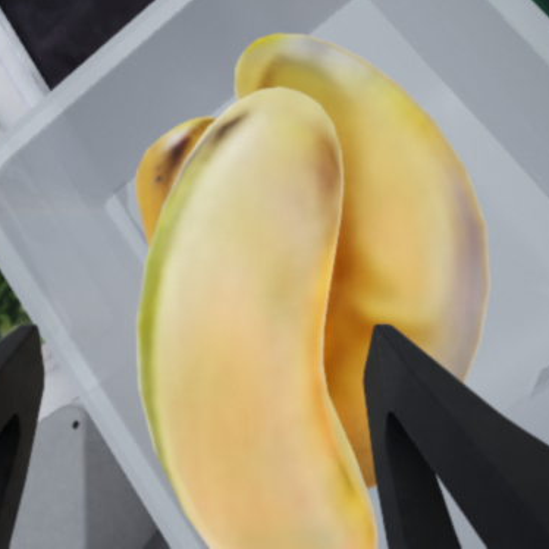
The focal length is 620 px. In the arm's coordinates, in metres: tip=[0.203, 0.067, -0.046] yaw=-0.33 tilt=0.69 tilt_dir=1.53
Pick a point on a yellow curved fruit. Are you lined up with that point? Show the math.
Yellow curved fruit: pixel (244, 377)
Where the gripper would land if lowered straight down: (234, 336)
Gap right in the image ≈ 0.002 m
Gap up in the image ≈ -0.010 m
Image right, in the arm's axes = (cos(yaw), sin(yaw)) = (cos(-0.33), sin(-0.33)) = (0.946, -0.324)
Image up, in the arm's axes = (-sin(yaw), cos(yaw)) = (0.324, 0.946)
Move = gap right × image right + gap up × image up = 0.002 × (0.946, -0.324) + (-0.010) × (0.324, 0.946) = (-0.001, -0.010) m
Goal = tip + move = (0.203, 0.067) + (-0.001, -0.010) = (0.202, 0.057) m
Length of the move = √((-0.001)² + (-0.010)²) = 0.010 m
Lined up (within 0.02 m)? 0.010 < 0.02, so yes
